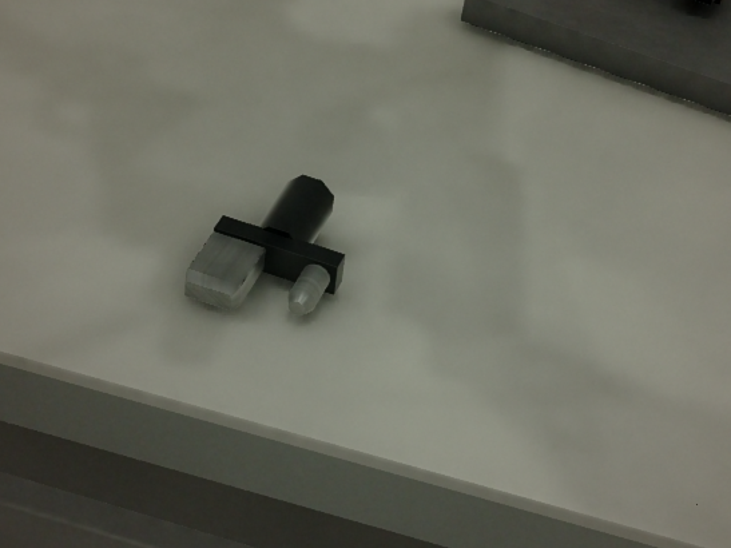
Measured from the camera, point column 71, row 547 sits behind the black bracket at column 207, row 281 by twenty-three inches.
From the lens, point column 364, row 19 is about eighteen inches away.
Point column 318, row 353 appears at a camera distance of thirteen inches.
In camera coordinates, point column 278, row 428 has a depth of twelve inches.
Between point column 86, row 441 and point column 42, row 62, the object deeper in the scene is point column 42, row 62.
